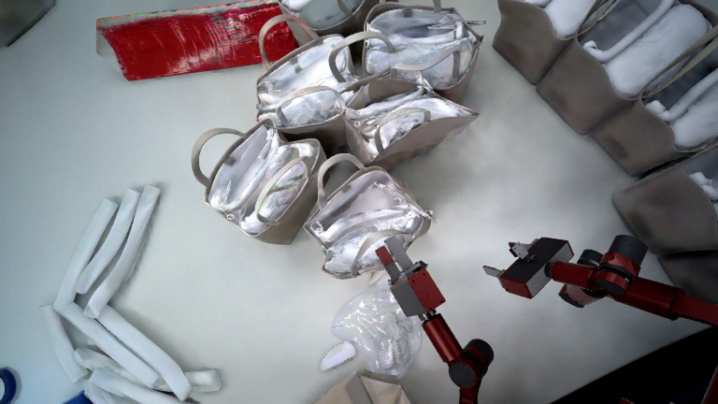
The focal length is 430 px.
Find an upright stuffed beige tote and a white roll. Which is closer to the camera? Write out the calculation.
Upright stuffed beige tote: pixel (369, 193), depth: about 115.1 cm
White roll: pixel (155, 353), depth: about 129.5 cm
Comparison: 115.1 < 129.5
Closer: upright stuffed beige tote
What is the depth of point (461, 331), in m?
1.272
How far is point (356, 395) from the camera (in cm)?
116.6
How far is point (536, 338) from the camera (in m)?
1.247
